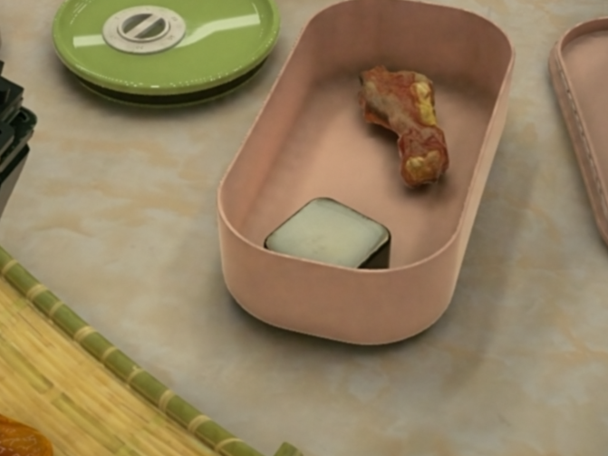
Kindly provide the distance between the meat at column 426, row 159 and the point at column 162, row 398.
A) 377 millimeters B) 171 millimeters
B
The green round disc at column 110, row 19: more than 1000 millimeters from the lens or not?
A) No B) Yes
A
Can you tell me which is farther away, the meat at column 426, row 159 or the point at column 162, row 398?
A) the point at column 162, row 398 B) the meat at column 426, row 159
B
The point at column 166, row 2 or the point at column 433, row 213: which one is farther away from the camera?
A) the point at column 433, row 213 B) the point at column 166, row 2
B
Depth check: which is nearer the camera, the point at column 125, row 45 or the point at column 554, row 376?
A) the point at column 554, row 376 B) the point at column 125, row 45
A
is the point at column 595, row 213 more distant from the lens than the point at column 458, row 439
A) No B) Yes
B
